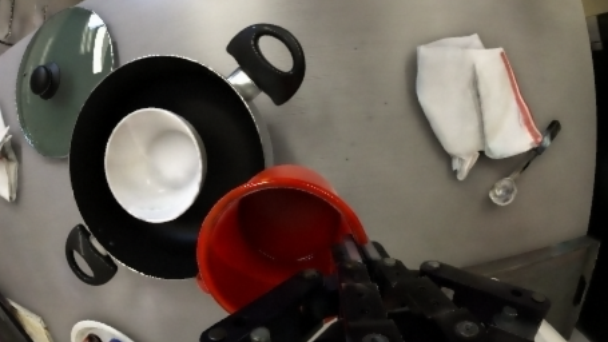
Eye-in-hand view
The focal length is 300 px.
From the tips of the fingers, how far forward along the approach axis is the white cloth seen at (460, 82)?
around 193 mm

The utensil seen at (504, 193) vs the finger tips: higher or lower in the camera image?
higher

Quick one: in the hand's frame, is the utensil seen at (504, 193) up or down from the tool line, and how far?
down: 22 mm

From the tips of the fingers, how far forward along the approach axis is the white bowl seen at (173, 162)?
around 223 mm

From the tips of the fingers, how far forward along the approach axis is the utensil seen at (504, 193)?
around 204 mm

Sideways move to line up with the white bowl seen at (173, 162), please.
left: 193 mm

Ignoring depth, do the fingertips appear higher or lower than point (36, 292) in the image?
higher

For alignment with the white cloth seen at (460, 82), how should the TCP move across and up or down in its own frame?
right: 180 mm / up: 129 mm

